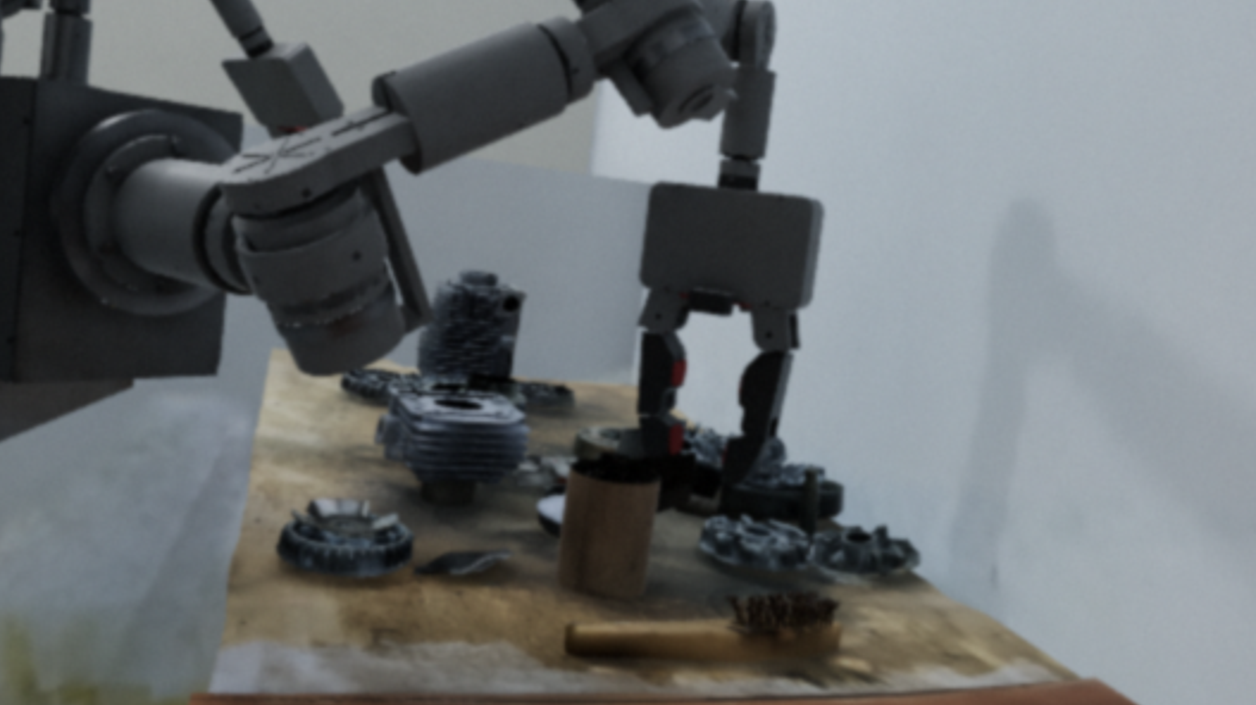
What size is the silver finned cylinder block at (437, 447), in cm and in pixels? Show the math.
Real size ≈ 15.9 cm
Opposite edges: (374, 444), (521, 453)
Size in pixels = √((521 - 374)² + (453 - 444)²) = 147 px
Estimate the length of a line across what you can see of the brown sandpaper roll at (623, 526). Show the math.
Real size ≈ 12.3 cm
Opposite edges: (614, 600), (632, 460)
Size in pixels = √((632 - 614)² + (600 - 460)²) = 141 px
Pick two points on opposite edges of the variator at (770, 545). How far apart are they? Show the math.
Real size ≈ 10.2 cm
Opposite edges: (701, 533), (810, 553)
Size in pixels = √((810 - 701)² + (553 - 533)²) = 111 px
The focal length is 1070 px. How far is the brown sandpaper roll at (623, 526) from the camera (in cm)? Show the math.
Depth = focal length · real size / size in pixels = 1070 · 12.3 / 141 = 93.3 cm
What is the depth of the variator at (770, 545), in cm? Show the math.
Depth = focal length · real size / size in pixels = 1070 · 10.2 / 111 = 98.3 cm
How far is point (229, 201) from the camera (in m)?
0.696
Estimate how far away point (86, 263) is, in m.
0.830
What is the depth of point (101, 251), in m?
0.824
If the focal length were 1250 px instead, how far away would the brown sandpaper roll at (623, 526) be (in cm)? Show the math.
Depth = focal length · real size / size in pixels = 1250 · 12.3 / 141 = 109.0 cm
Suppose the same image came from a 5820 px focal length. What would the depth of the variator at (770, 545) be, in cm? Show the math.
Depth = focal length · real size / size in pixels = 5820 · 10.2 / 111 = 534.8 cm
